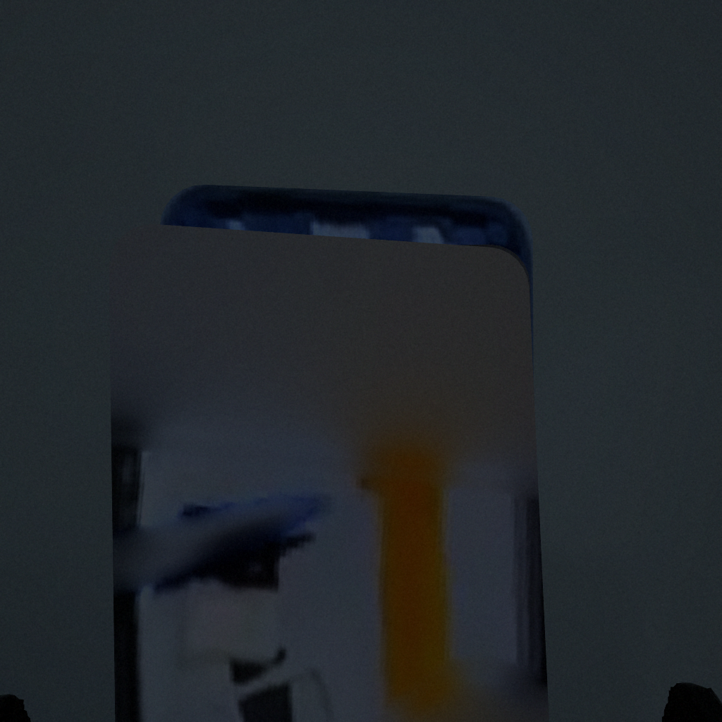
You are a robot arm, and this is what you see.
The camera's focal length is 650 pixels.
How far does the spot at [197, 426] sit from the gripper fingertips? 0.057 metres
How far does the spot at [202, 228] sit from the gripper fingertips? 0.087 metres
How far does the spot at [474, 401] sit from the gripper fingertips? 0.058 metres
